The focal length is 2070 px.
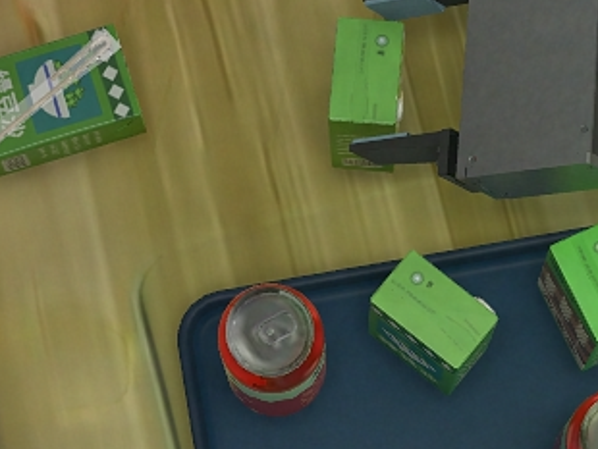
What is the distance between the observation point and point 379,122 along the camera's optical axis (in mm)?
1201

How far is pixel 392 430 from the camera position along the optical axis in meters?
1.254

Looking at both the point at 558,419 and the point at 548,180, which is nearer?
the point at 548,180

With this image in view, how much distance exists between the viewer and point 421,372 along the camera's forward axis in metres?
1.248

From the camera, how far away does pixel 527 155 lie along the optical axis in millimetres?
1102

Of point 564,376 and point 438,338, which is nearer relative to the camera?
point 438,338

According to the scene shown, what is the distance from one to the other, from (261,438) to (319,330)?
0.382 ft

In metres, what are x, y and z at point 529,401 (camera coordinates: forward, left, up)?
(1.257, -0.140, -0.108)

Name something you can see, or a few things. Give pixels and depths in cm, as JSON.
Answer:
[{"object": "green drink box", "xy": [402, 320], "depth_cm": 116.7}]

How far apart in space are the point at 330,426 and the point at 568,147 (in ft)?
0.864

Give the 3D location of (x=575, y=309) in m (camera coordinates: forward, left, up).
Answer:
(1.177, -0.157, -0.048)

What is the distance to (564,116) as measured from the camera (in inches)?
43.10

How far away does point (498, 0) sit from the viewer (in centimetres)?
114.1

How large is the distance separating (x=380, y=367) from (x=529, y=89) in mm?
232

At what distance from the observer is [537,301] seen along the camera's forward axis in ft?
4.176

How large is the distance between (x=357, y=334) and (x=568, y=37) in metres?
0.257

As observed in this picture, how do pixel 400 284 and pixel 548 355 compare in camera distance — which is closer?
pixel 400 284

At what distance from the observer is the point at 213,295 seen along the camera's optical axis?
1.266 m
